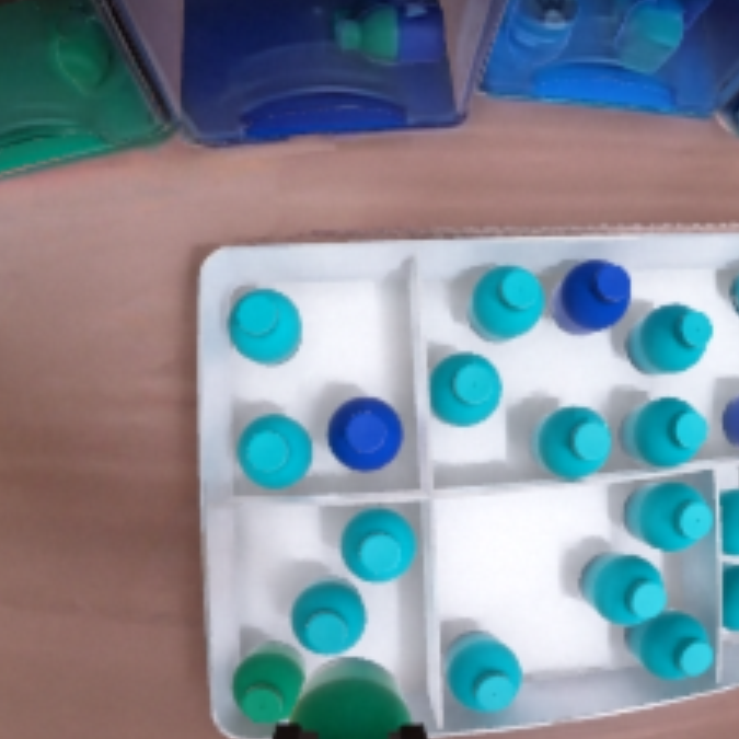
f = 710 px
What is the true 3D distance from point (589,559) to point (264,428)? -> Approximately 0.132 m
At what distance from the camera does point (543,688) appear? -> Approximately 0.243 m
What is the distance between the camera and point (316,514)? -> Approximately 0.257 m
